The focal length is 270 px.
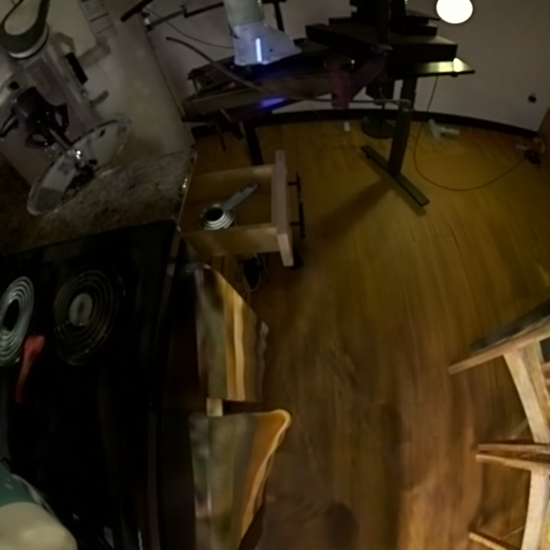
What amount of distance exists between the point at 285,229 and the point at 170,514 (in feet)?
1.621

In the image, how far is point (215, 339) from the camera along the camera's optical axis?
0.365 m

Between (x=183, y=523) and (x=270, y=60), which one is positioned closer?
(x=183, y=523)

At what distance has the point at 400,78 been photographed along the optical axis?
0.652 meters

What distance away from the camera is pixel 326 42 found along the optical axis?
771 mm

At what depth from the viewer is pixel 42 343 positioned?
0.330 m

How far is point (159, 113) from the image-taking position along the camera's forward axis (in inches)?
58.19

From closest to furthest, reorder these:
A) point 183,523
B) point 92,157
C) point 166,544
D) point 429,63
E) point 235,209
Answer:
point 166,544 → point 183,523 → point 92,157 → point 235,209 → point 429,63

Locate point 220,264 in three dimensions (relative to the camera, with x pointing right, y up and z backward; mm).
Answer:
(-173, 34, -857)

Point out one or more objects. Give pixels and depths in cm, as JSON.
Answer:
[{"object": "red utensil", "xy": [31, 346], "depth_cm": 32.3}, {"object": "striped dish towel", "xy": [235, 485], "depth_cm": 29.0}, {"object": "nested metal cups", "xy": [219, 217], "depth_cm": 57.9}]

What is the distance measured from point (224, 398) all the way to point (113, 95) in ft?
4.770

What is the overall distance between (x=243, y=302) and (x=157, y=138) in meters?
1.503

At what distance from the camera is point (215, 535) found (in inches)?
9.27

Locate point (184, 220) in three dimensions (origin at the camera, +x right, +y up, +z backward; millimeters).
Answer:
(-224, 135, -642)

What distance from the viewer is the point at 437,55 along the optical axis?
2.207 feet

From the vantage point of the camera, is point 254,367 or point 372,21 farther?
point 372,21

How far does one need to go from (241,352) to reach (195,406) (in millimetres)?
123

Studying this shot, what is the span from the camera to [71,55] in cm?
62.8
